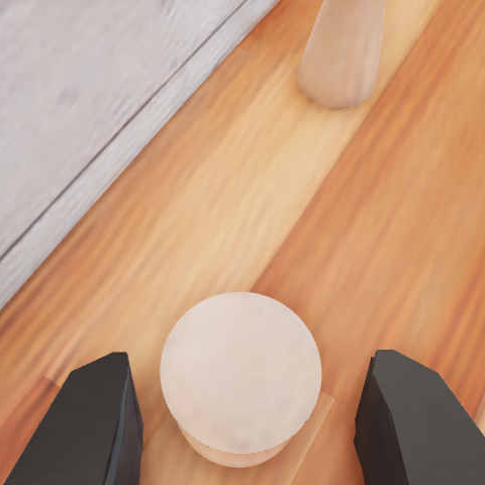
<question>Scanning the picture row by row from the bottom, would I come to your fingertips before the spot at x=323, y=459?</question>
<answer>No.</answer>
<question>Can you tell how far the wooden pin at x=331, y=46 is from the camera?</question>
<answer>142 millimetres.</answer>
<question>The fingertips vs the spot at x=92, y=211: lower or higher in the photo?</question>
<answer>Lower.</answer>
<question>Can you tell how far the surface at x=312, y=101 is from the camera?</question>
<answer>159 millimetres.</answer>
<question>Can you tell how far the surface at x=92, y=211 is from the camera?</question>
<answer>141 millimetres.</answer>
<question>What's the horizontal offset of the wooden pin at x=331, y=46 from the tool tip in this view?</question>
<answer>Right: 25 millimetres.</answer>
